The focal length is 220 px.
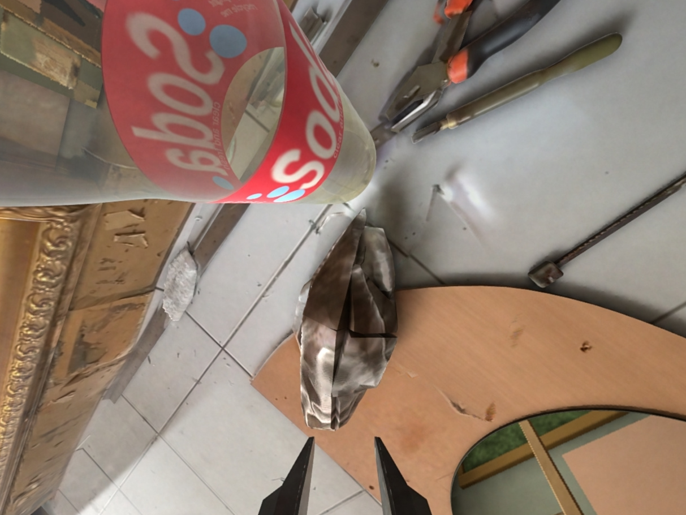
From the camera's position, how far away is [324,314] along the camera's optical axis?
22.0cm

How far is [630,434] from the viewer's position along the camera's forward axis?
213 mm

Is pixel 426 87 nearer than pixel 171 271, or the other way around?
pixel 426 87

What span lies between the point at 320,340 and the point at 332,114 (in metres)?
0.19

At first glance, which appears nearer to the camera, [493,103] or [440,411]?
[493,103]

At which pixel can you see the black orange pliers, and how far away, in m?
[545,0], 0.167 m

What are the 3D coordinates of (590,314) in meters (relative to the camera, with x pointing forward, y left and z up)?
(0.205, -0.229, -0.054)

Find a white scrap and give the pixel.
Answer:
(182, 291)

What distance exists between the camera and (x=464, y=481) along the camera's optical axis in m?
0.27

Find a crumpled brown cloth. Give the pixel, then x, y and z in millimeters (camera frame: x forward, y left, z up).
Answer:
[345, 284], at (215, -1, -27)

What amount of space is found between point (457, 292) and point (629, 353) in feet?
0.50

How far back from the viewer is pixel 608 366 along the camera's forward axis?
0.686ft

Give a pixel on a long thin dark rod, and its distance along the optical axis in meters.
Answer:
(547, 274), 0.207 meters

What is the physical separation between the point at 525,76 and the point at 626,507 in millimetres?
433

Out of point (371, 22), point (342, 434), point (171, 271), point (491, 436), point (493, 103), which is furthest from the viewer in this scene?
point (171, 271)

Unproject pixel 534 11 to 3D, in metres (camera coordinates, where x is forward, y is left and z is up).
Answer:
(0.170, -0.147, 0.188)

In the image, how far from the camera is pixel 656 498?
0.716 ft

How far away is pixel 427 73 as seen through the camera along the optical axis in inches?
7.84

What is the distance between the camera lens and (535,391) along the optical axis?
0.23 m

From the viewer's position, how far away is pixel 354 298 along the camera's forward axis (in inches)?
8.31

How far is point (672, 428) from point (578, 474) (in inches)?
3.76
